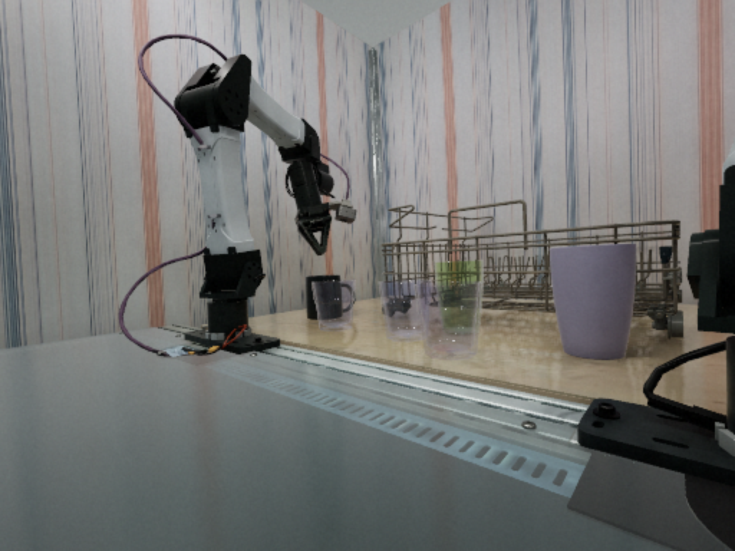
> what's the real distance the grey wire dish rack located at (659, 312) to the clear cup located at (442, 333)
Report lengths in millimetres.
300 mm
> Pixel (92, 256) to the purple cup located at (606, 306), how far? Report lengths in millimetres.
876 mm
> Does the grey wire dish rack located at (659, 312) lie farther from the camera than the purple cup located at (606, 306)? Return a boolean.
true
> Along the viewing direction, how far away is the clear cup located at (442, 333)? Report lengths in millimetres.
413 mm
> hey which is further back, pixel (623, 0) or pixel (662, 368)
pixel (623, 0)
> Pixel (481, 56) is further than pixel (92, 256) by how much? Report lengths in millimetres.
371 mm
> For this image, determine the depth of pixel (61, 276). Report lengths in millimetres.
670 mm
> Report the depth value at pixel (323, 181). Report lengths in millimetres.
825 mm
